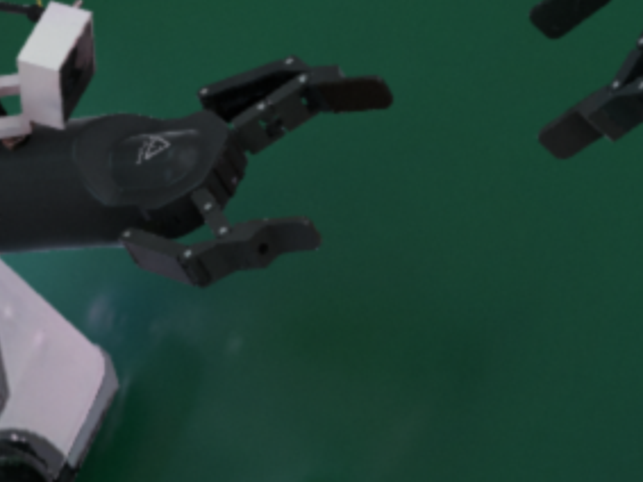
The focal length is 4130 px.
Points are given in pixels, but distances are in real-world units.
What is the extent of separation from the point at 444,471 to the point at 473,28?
54.1 cm

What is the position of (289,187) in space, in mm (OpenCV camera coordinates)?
(-31, -52, 4029)

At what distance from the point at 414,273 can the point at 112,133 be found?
1.604 metres

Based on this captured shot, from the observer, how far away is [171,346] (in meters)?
3.990

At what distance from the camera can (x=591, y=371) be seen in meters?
3.620

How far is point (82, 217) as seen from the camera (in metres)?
2.238

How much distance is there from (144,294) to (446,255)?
376 mm

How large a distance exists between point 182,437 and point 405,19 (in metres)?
0.491

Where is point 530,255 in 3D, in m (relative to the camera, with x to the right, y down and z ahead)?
(0.190, 0.013, 3.759)

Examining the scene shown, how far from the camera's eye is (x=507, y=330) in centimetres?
371.6

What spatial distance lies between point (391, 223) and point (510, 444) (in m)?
0.352

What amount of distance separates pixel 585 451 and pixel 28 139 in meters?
1.379

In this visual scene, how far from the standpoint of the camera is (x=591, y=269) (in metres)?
3.699

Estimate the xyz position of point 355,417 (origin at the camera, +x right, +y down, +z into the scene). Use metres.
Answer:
(0.031, 0.161, 3.769)

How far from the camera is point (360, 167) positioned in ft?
13.066

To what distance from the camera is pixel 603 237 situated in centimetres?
371.5

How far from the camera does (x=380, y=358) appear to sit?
379.7 centimetres

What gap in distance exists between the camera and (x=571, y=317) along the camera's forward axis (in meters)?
3.677
